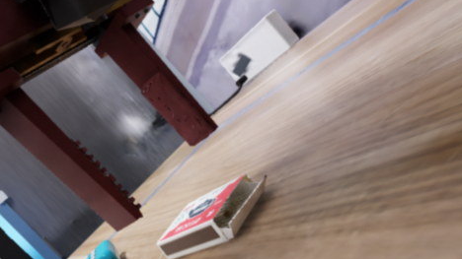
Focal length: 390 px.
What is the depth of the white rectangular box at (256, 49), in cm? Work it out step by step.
Physical size: about 14.3 cm
Edges: (229, 73), (287, 24)
Size in pixels = sqrt((287 - 229)^2 + (73 - 24)^2) = 76 px
Depth = focal length * physical size / size in pixels = 390 * 14.3 / 76 = 73.4 cm
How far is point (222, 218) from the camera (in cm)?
18.8
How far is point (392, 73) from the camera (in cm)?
19.4
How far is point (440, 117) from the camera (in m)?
0.126
